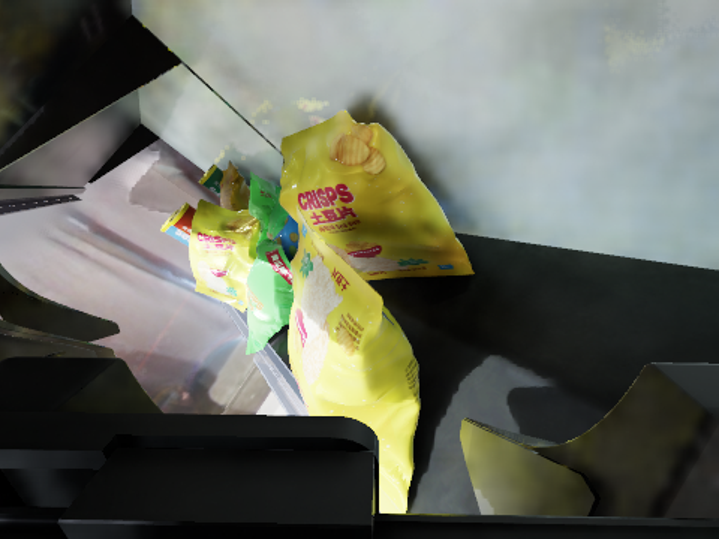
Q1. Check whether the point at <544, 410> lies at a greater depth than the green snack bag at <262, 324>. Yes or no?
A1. no

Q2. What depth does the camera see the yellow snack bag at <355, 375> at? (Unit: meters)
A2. 0.222m

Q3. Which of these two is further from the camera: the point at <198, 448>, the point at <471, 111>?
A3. the point at <471, 111>

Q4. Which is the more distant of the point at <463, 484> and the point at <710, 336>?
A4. the point at <463, 484>

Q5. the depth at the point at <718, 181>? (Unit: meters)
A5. 0.167m

